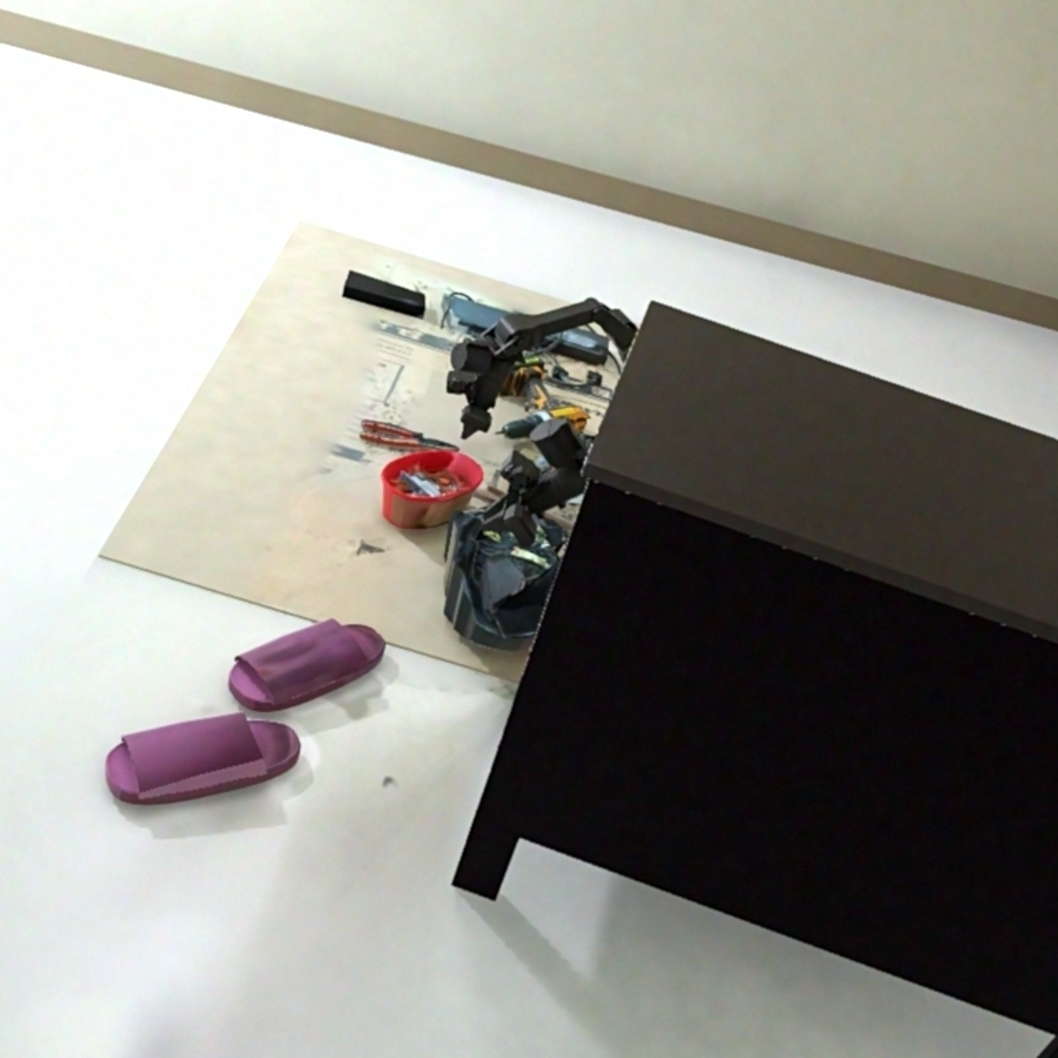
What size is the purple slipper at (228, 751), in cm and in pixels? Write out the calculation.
Actual span ≈ 28.2 cm
Edges: (106, 778), (297, 736)
Span in the image = √((297 - 106)² + (778 - 736)²) = 196 px
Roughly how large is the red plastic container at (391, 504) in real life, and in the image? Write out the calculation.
Actual span ≈ 18.2 cm
Edges: (383, 491), (476, 488)
Span in the image = √((476 - 383)² + (491 - 488)²) = 93 px
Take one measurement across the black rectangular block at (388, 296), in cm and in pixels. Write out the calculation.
Actual span ≈ 21.2 cm
Edges: (344, 282), (425, 308)
Span in the image = √((425 - 344)² + (308 - 282)²) = 85 px
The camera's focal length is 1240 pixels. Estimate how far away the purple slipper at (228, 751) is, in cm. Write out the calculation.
Distance = focal length × actual span / span in the image = 1240 × 28.2 / 196 = 178.4 cm
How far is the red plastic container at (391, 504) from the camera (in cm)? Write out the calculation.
Distance = focal length × actual span / span in the image = 1240 × 18.2 / 93 = 242.7 cm
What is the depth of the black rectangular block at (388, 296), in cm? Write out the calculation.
Distance = focal length × actual span / span in the image = 1240 × 21.2 / 85 = 309.3 cm
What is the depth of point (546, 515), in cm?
251.0
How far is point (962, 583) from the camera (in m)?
1.324
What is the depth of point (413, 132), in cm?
399.8
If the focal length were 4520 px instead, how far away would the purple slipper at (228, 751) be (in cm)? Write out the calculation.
Distance = focal length × actual span / span in the image = 4520 × 28.2 / 196 = 650.3 cm
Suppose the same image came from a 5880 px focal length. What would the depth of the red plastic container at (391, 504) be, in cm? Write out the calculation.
Distance = focal length × actual span / span in the image = 5880 × 18.2 / 93 = 1150.7 cm
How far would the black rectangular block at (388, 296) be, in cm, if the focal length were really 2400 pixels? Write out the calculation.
Distance = focal length × actual span / span in the image = 2400 × 21.2 / 85 = 598.6 cm
